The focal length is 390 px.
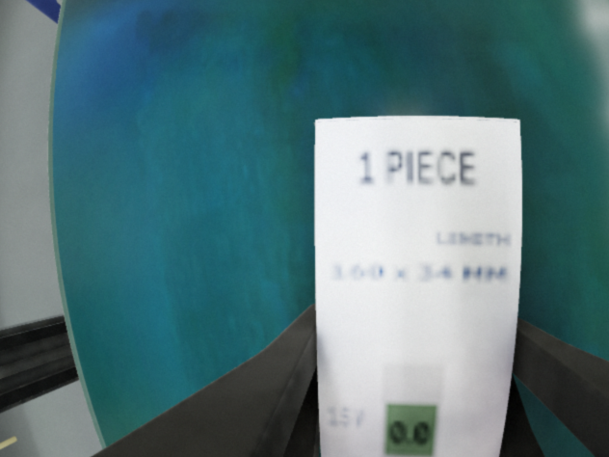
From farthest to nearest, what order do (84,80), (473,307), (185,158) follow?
(84,80)
(185,158)
(473,307)

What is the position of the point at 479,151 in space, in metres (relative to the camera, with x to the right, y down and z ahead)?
(0.033, -0.016, 0.069)

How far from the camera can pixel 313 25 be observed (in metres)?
0.149

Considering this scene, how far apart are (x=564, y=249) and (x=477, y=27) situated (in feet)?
0.305

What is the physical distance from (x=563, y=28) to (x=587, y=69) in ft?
0.067

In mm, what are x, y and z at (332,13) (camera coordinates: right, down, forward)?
(9, -91, 147)

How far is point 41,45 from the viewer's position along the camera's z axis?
1.283 meters

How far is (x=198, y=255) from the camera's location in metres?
0.160

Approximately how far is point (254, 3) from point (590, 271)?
0.590 feet

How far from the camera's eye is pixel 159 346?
166 millimetres

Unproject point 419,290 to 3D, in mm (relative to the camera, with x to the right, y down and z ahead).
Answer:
(23, 12, 73)

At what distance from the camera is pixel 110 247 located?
175 mm

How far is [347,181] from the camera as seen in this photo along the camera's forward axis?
0.251 feet

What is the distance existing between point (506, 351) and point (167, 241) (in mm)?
142

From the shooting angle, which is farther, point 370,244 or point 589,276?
point 589,276

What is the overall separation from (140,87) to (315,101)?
0.302 ft

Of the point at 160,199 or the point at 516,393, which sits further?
the point at 160,199

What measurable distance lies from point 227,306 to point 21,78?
182.5 centimetres

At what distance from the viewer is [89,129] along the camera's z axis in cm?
18.3

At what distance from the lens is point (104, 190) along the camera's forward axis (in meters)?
0.178

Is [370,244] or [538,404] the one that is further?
[538,404]

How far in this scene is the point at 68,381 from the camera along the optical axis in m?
0.480

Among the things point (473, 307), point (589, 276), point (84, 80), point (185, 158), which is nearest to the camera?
point (473, 307)
